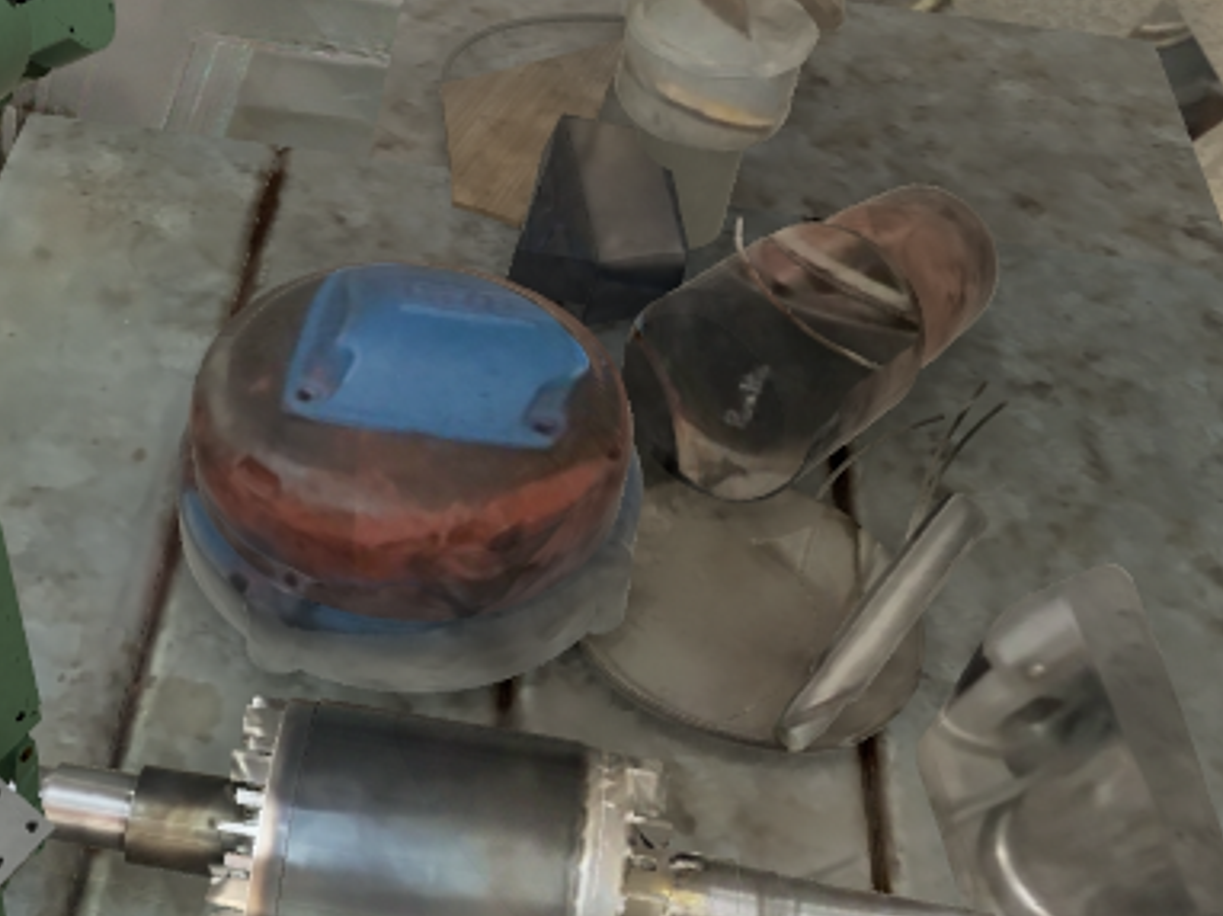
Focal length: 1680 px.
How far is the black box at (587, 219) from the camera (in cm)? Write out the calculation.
Actual size ≈ 11.1 cm
Edges: (528, 202), (687, 248)
Apparent size = sqrt((687 - 528)^2 + (248 - 202)^2) = 166 px
Distance = focal length * actual size / apparent size = 1680 * 11.1 / 166 = 112.3 cm
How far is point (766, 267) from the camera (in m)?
0.953
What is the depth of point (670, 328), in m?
0.944
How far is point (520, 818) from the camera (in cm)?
69.3
